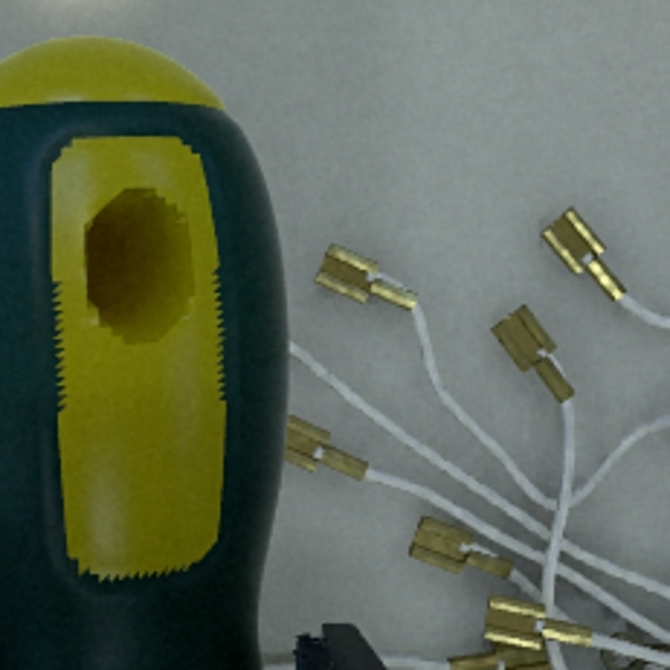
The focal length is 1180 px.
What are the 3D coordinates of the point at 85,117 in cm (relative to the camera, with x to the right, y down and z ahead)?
(-1.8, -1.5, 8.1)

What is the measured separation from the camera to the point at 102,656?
0.083 meters

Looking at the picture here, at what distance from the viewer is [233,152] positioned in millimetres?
87

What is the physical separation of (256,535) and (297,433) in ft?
0.293

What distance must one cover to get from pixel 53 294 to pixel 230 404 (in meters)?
0.015

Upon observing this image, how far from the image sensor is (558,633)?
7.04 inches

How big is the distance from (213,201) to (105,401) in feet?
0.054

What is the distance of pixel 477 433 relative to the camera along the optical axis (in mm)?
183

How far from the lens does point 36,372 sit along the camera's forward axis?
3.09 inches

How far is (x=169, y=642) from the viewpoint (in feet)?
0.278

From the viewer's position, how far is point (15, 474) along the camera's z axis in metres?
0.080

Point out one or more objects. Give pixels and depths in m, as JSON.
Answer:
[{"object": "short white wire", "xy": [456, 546], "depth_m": 0.184}]

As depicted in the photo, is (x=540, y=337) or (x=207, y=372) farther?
(x=540, y=337)

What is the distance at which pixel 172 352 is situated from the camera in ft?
0.266

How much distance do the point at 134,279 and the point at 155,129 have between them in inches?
0.57

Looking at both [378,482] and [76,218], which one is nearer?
[76,218]

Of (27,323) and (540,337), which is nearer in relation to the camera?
(27,323)

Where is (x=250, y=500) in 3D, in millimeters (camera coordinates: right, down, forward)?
(-6, 12, 87)
